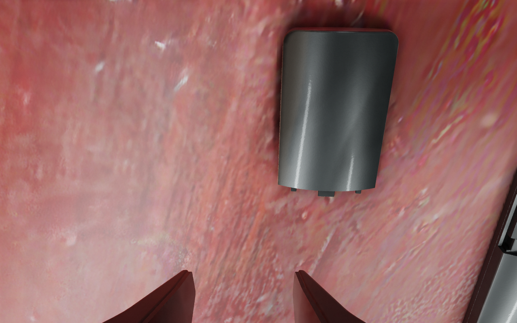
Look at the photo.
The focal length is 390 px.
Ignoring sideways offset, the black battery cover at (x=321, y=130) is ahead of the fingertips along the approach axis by 4.2cm.
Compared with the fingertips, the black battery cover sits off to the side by 2.6cm to the right.
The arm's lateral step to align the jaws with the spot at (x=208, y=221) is 1.6cm to the left.
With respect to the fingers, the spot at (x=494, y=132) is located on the right.
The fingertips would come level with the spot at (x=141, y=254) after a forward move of 4.0cm.
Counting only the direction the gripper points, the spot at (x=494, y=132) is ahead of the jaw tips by 4.6cm.
